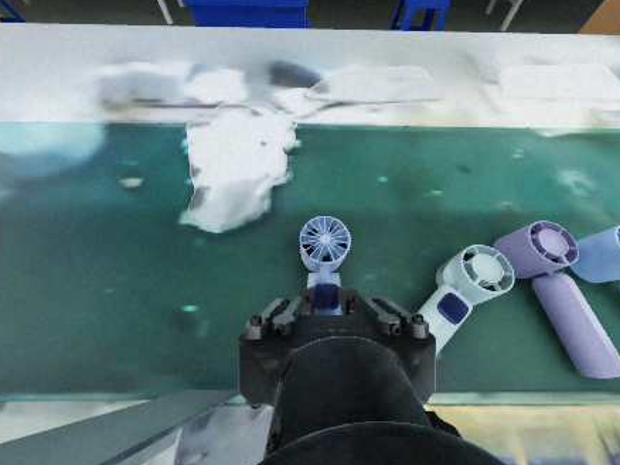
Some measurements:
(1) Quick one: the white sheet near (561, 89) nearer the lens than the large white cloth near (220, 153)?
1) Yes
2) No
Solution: 2
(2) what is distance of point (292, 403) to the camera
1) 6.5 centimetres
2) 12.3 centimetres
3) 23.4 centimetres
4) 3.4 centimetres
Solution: 1
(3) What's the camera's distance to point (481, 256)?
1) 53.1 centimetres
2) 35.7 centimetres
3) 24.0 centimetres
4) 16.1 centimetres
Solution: 3
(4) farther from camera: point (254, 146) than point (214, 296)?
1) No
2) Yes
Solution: 2
